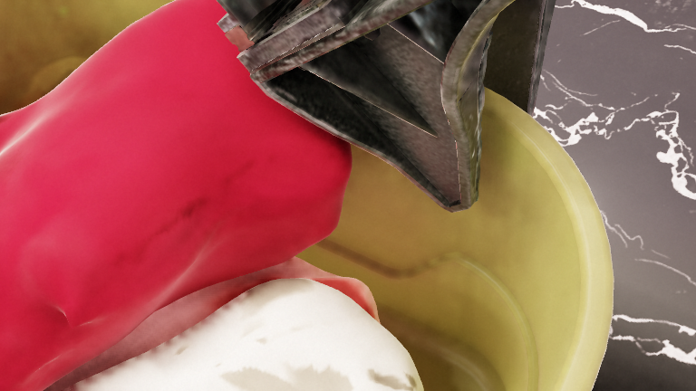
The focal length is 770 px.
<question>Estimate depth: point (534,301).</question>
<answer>274 mm</answer>
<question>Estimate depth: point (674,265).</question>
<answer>378 mm</answer>
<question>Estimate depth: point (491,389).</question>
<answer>356 mm</answer>
